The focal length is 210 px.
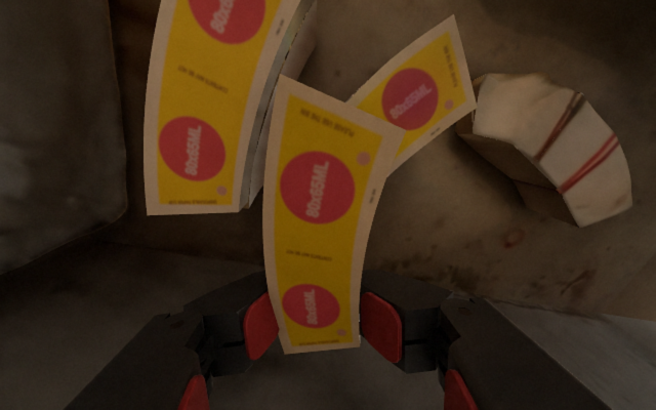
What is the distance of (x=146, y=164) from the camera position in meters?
0.125

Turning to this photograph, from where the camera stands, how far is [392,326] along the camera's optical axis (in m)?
0.114

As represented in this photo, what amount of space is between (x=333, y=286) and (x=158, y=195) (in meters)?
0.120

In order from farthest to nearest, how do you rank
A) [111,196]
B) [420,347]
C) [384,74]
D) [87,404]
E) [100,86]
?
1. [111,196]
2. [100,86]
3. [384,74]
4. [420,347]
5. [87,404]

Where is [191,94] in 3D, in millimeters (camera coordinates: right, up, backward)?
(-74, 60, -115)

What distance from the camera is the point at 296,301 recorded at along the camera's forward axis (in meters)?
0.133

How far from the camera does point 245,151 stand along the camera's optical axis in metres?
0.127

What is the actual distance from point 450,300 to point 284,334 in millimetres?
107

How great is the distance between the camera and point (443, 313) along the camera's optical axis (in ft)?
0.338

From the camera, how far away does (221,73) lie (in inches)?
4.46

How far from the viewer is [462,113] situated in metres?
0.142

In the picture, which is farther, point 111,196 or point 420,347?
point 111,196

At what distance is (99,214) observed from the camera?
0.221m

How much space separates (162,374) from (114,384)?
1.5 cm

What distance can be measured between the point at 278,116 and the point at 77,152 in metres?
0.225

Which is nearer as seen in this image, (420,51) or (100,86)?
(420,51)

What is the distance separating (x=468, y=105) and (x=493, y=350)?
5.45 inches

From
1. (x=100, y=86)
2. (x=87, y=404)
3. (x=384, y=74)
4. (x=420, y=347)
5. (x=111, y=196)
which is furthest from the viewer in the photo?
(x=111, y=196)

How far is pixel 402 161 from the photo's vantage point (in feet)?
0.496

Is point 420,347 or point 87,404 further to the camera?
point 420,347

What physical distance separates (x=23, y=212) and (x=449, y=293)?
0.293m

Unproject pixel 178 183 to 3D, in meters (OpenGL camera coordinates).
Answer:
(-0.091, 0.013, -0.130)

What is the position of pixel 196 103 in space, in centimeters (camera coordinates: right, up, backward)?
(-7.2, 5.6, -11.7)
